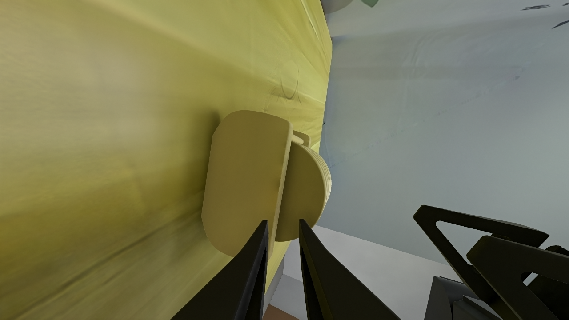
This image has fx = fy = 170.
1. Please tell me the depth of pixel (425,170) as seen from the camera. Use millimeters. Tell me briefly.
I'd estimate 587 mm.
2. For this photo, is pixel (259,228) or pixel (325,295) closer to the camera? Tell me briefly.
pixel (325,295)
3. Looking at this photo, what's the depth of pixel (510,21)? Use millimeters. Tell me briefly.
386 mm from the camera.
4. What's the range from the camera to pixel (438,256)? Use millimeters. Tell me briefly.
It's 632 mm away.
